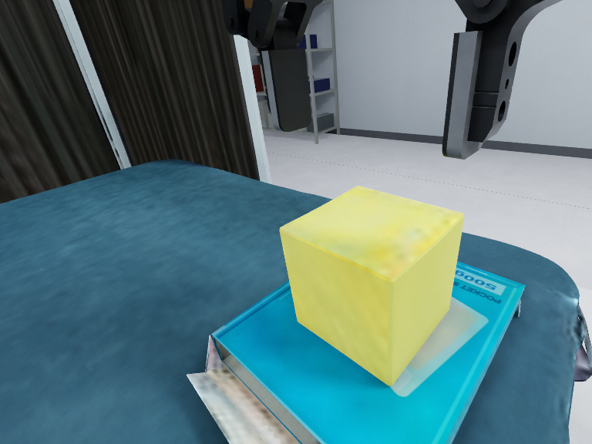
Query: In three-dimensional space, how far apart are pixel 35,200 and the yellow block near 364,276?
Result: 602 mm
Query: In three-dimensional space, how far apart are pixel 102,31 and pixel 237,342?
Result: 1082 mm
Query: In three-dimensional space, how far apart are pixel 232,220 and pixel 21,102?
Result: 798 mm
